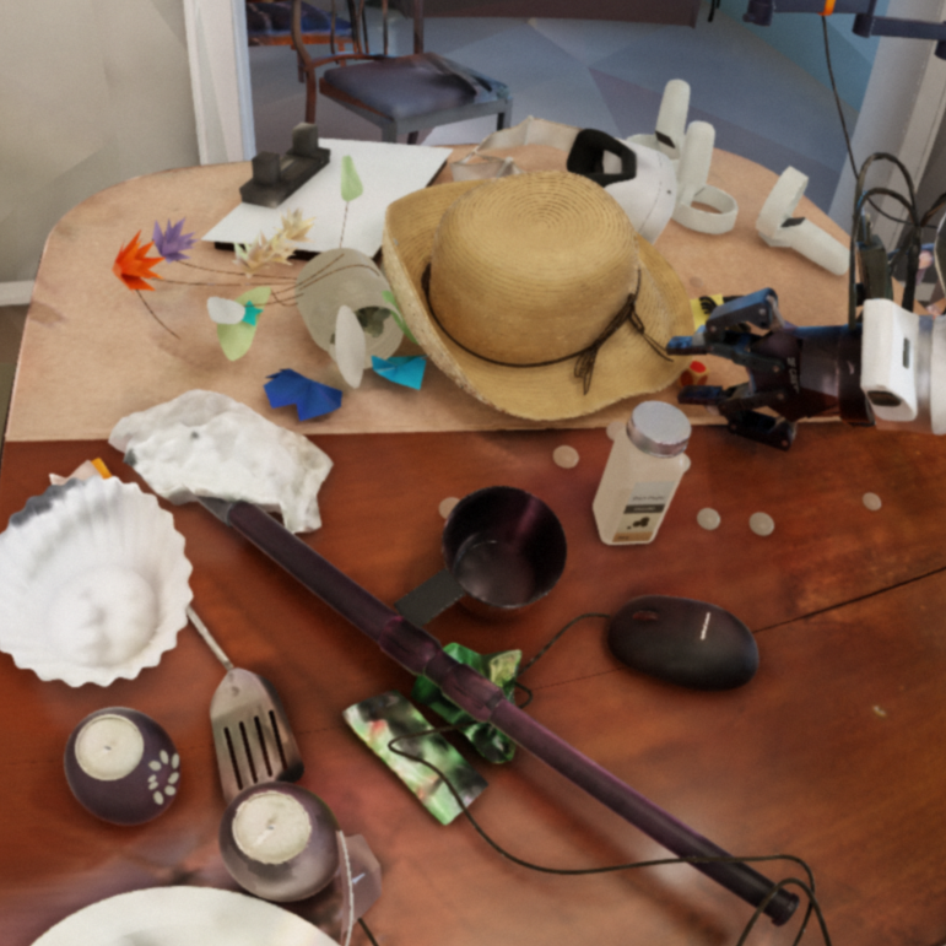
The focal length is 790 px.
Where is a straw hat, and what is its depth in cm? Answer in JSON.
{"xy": [599, 323], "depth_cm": 64.6}
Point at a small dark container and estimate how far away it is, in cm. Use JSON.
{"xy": [515, 553], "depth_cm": 55.8}
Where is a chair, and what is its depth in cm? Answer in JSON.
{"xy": [453, 88], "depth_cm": 213.3}
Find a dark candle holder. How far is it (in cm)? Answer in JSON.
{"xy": [279, 821], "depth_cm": 36.7}
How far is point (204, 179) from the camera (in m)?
0.98
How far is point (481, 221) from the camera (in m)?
0.64
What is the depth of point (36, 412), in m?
0.66
